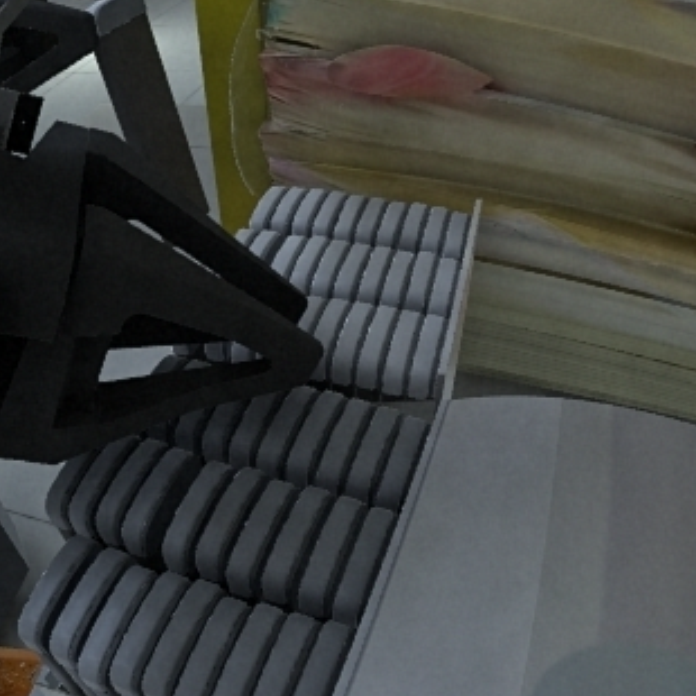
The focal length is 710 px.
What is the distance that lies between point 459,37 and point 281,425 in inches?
7.55

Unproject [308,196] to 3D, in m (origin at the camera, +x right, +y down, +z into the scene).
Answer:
(-0.016, -0.064, 0.293)

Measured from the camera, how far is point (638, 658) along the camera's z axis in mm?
125

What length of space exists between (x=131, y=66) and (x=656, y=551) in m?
0.25

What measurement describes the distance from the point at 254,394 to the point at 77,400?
0.05 meters

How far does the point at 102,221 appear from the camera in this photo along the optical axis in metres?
0.14

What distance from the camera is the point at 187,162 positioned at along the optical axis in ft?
0.98

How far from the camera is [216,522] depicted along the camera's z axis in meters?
0.17

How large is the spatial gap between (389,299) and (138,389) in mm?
100

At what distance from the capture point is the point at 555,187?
308 millimetres

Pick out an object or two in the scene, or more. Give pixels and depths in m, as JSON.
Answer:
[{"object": "stacked notebooks", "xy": [557, 239], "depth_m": 0.304}]

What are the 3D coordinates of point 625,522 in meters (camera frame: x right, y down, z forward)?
(0.064, 0.038, 0.150)

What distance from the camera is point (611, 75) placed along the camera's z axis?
279 mm

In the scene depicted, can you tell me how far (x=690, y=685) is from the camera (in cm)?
12.0

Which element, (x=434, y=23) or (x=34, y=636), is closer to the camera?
(x=34, y=636)

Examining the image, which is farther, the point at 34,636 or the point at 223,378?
the point at 223,378

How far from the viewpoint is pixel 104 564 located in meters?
0.16
